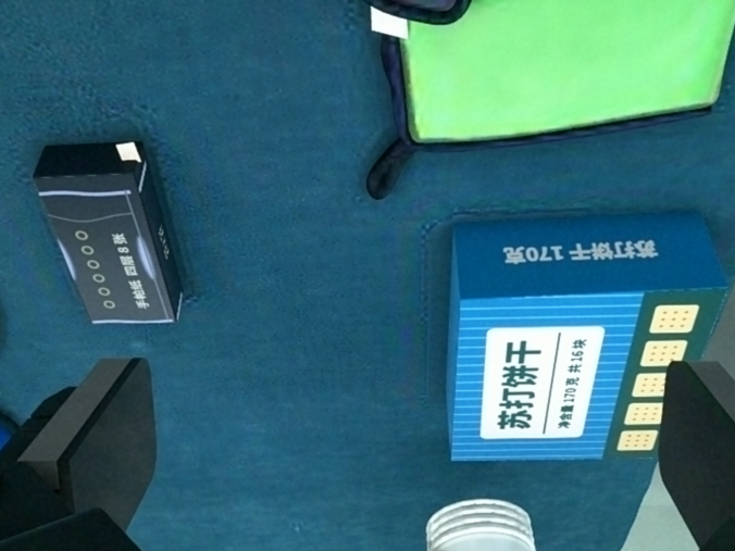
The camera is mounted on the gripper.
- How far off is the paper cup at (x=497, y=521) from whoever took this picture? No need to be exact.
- 22in
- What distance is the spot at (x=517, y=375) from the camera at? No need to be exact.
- 20in
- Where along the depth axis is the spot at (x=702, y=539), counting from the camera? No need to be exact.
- 5in
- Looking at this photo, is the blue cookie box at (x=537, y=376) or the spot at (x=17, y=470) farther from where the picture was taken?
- The blue cookie box at (x=537, y=376)
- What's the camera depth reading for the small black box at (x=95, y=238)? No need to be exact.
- 18in
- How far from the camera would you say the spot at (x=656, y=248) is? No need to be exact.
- 18in
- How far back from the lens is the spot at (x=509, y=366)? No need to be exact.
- 19in
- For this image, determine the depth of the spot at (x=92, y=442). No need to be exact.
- 5in
